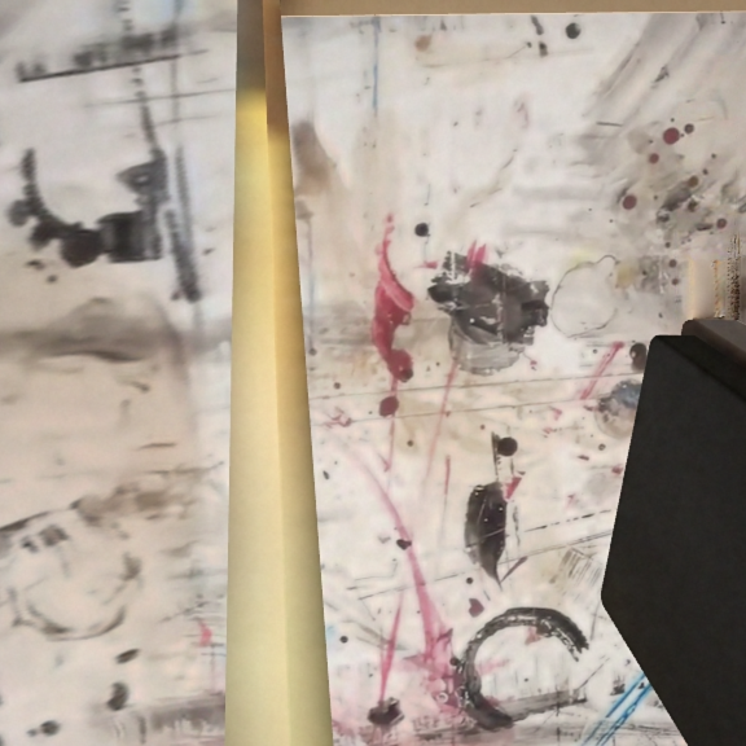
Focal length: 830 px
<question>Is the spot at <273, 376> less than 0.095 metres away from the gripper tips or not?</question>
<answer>Yes</answer>
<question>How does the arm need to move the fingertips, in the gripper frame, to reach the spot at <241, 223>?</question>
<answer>0.006 metres left, 0.005 metres up and 0.079 metres forward to get there.</answer>
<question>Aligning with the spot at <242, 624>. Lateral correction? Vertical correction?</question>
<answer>0.004 metres left and 0.026 metres down, then it's aligned.</answer>
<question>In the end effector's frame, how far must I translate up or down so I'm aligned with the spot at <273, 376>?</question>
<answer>The TCP, moving up or down in the gripper's own frame to center on the spot at <273, 376>, needs to go 0.010 metres down.</answer>
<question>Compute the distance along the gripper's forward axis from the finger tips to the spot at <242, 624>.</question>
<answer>0.013 metres more.</answer>
